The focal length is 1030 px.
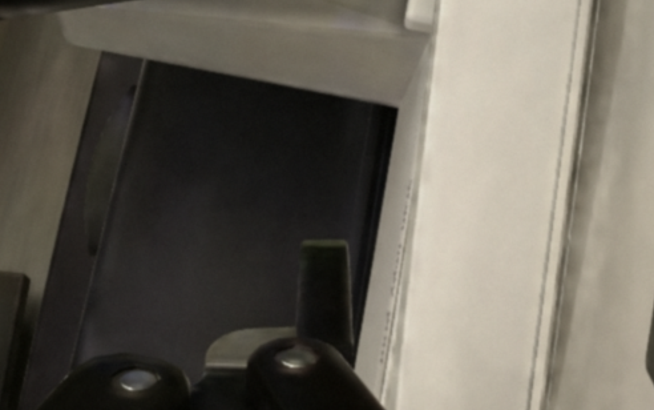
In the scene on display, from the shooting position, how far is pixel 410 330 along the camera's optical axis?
0.233 metres

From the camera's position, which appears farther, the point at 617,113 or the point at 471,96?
the point at 617,113

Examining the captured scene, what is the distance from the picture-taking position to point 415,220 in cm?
24.1

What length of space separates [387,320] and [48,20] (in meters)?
1.189

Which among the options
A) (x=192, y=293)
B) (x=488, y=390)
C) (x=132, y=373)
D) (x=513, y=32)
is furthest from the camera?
(x=192, y=293)

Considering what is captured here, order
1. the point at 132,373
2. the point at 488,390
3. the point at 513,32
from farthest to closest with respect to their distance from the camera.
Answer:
the point at 513,32
the point at 488,390
the point at 132,373

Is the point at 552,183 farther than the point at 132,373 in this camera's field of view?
Yes

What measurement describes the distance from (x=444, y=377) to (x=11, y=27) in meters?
1.252

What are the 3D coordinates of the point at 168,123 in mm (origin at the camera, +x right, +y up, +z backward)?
(-73, 37, -472)

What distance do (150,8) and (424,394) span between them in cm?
16.8

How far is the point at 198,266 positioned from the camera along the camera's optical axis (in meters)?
0.444

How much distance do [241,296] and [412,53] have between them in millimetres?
149

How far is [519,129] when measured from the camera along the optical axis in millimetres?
244

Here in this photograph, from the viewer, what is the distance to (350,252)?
1.395 feet

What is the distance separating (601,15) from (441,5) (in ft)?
0.176

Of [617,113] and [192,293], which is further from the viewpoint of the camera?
[192,293]

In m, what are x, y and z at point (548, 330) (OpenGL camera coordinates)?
(0.050, -0.028, -0.232)

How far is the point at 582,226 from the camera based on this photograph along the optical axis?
25.6 centimetres

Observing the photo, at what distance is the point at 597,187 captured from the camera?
0.858 ft

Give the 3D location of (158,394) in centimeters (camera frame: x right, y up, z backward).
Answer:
(-1.9, -2.1, -11.4)

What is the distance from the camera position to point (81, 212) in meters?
0.545

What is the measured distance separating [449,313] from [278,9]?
0.132 metres

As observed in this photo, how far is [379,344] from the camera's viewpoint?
0.294 metres
